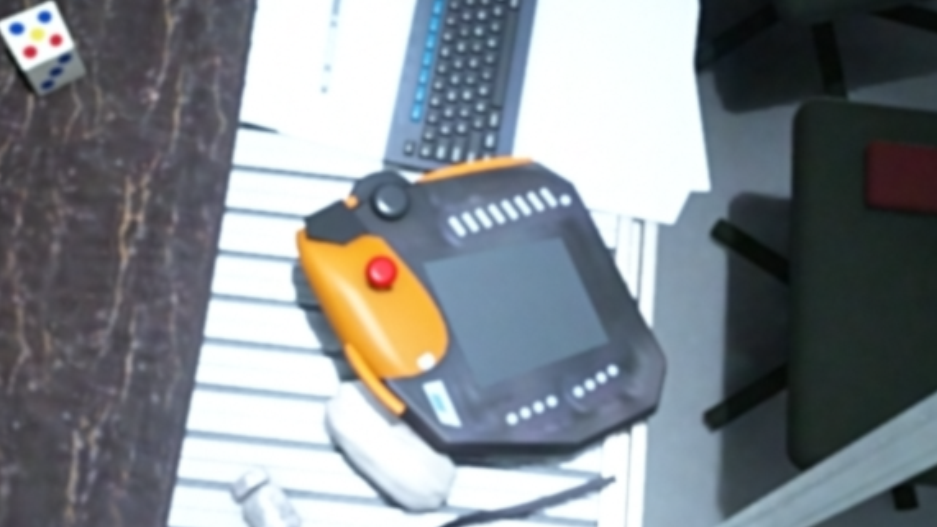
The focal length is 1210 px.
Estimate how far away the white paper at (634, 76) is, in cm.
123.1
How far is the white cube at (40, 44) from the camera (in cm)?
113.5
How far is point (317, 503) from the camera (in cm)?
108.9
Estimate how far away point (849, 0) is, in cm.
166.2
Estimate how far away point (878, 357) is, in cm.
147.2
